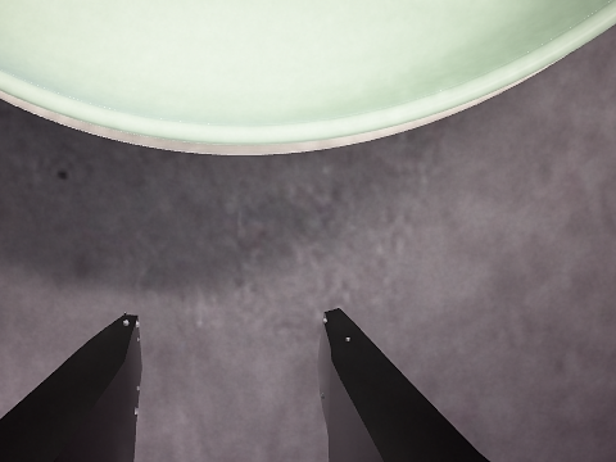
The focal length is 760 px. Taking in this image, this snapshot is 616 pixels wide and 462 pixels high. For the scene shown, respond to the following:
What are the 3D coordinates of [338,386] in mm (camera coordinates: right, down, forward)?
(4, 20, 95)

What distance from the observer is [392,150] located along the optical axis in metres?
0.184

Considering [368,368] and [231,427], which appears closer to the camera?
[368,368]

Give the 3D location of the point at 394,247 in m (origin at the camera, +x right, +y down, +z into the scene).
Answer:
(0.022, 0.004, 0.191)

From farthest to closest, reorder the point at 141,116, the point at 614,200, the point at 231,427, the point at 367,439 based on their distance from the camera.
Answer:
the point at 231,427
the point at 614,200
the point at 141,116
the point at 367,439

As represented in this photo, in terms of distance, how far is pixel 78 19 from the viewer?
14.0 centimetres

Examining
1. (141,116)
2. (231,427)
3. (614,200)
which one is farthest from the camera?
(231,427)

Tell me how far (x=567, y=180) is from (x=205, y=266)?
0.300 ft

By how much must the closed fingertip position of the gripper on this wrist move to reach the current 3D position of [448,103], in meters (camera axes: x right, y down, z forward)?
(0.034, -0.038, 0.008)

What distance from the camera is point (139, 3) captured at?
14.2cm

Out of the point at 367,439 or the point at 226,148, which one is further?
the point at 226,148

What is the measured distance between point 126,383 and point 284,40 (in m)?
0.073

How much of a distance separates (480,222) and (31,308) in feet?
0.390

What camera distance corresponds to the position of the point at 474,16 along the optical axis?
0.135 metres

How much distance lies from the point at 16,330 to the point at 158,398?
0.043 m

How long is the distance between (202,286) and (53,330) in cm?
4.3

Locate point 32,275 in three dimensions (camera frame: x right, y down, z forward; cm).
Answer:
(-7.2, 1.2, 19.5)

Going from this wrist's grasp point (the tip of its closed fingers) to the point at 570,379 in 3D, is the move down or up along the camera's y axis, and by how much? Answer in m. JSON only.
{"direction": "down", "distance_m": 0.021}

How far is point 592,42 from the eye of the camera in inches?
6.93

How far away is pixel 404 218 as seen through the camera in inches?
7.43

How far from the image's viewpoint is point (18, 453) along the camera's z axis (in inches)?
3.03

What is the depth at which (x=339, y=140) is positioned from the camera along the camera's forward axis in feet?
0.439

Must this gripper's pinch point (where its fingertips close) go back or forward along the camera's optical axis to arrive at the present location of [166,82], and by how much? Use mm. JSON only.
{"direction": "forward", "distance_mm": 22}

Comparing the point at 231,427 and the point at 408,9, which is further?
the point at 231,427

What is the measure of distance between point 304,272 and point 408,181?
1.37 inches

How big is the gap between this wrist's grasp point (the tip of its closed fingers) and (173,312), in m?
0.086

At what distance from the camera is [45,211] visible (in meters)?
0.190
